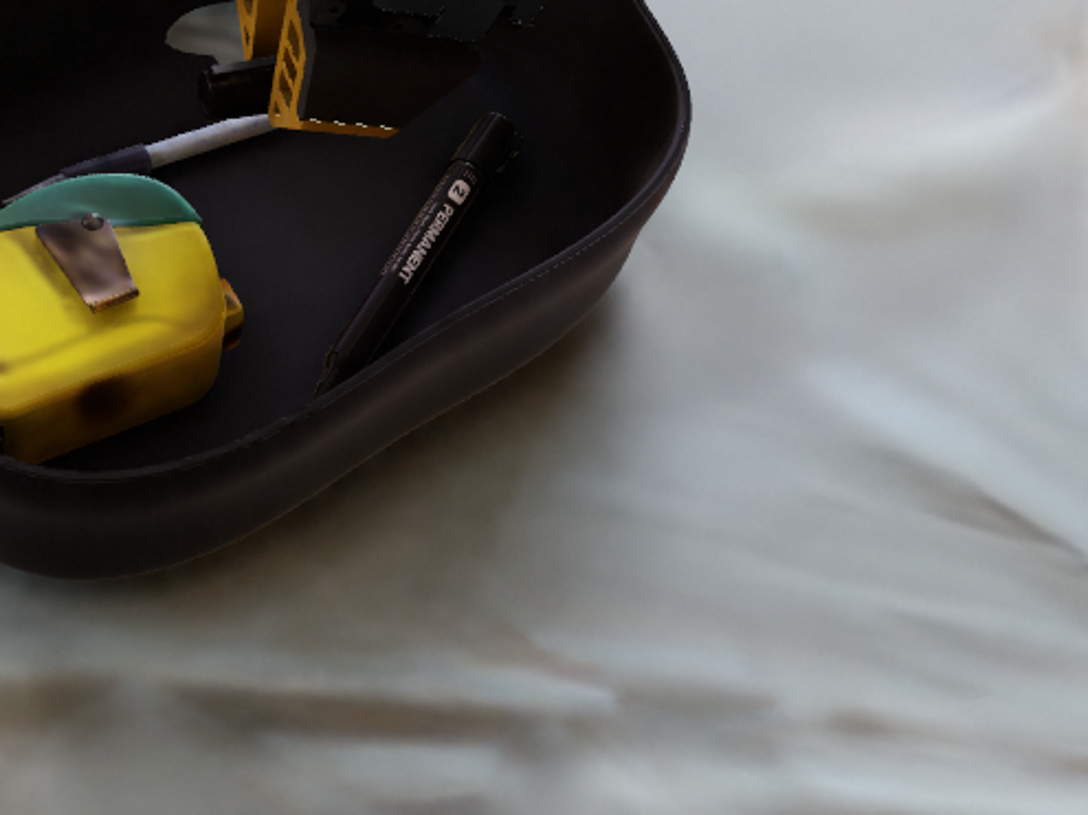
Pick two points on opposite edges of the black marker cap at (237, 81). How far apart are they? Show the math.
Physical span ≈ 1.8 cm
Opposite edges: (234, 61), (243, 118)
Span in the image = √((243 - 234)² + (118 - 61)²) = 58 px
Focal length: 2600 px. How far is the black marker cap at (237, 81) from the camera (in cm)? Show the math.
Depth = focal length · physical span / span in the image = 2600 · 1.8 / 58 = 80.7 cm
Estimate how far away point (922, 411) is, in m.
0.849
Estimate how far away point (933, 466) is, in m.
0.831
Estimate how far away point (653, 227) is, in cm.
87.9
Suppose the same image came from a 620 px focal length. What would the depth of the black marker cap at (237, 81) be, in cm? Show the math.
Depth = focal length · physical span / span in the image = 620 · 1.8 / 58 = 19.2 cm
